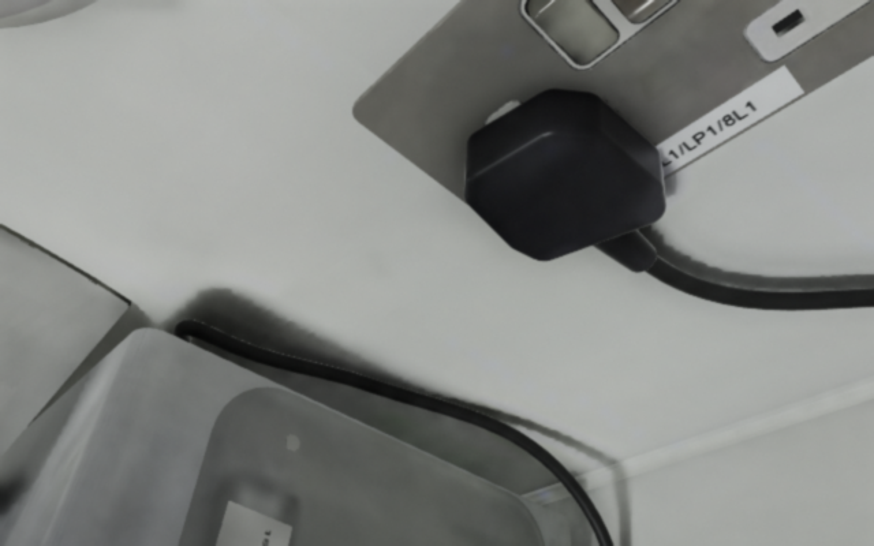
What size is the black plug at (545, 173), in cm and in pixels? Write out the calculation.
Physical span ≈ 5.7 cm
Endpoints: (464, 163), (664, 188)
Apparent span = √((664 − 464)² + (188 − 163)²) = 202 px
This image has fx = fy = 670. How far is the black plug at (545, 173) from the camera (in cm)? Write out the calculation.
Distance from the camera = focal length × physical span / apparent span = 670 × 5.7 / 202 = 18.9 cm
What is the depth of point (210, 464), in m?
0.224
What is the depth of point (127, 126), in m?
0.206
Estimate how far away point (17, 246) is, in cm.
24.4
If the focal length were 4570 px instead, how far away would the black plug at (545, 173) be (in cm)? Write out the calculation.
Distance from the camera = focal length × physical span / apparent span = 4570 × 5.7 / 202 = 129.0 cm
